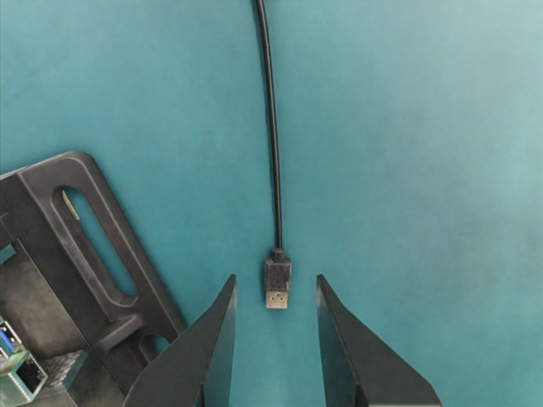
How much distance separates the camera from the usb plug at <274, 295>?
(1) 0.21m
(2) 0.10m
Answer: 1
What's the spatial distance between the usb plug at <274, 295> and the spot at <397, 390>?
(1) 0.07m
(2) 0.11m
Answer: 2
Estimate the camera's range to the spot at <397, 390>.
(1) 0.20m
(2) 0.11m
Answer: 2
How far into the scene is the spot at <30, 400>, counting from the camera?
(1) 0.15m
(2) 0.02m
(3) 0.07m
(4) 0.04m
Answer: 1
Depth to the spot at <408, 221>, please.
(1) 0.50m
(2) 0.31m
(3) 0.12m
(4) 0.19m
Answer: 4
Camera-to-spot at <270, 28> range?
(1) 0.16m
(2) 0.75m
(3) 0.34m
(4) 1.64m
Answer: 1
